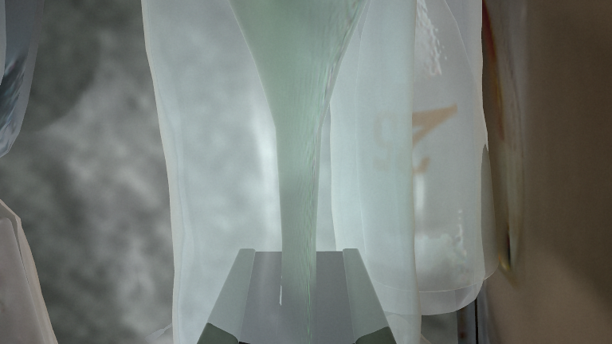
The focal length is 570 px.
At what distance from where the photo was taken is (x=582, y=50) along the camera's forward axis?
0.144 metres

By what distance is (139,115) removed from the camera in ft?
0.777

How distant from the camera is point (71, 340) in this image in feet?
0.842

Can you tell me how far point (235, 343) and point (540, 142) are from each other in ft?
0.367

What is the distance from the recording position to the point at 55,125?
0.772ft

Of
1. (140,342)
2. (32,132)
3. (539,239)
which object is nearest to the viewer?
(539,239)

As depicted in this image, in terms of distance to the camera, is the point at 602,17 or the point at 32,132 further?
the point at 32,132

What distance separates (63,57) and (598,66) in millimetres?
192

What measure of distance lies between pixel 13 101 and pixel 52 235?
0.243 ft

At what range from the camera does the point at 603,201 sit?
0.141 m

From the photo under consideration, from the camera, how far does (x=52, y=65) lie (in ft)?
0.752

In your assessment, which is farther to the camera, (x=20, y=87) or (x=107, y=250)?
(x=107, y=250)

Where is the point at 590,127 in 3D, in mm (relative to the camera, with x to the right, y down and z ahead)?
(71, -11, 144)

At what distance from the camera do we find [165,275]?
0.252 meters

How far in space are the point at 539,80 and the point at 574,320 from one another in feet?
0.231

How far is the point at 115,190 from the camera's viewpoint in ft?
0.800

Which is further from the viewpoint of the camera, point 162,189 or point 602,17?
point 162,189

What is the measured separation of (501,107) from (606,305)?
0.272 feet

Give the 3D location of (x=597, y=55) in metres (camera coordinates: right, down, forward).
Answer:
(0.070, -0.028, 0.137)

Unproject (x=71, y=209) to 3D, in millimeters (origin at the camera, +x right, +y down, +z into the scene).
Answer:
(-100, 16, 243)

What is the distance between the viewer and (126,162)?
241 mm

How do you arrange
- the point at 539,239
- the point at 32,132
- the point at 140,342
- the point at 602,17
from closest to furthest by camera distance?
the point at 602,17
the point at 539,239
the point at 32,132
the point at 140,342
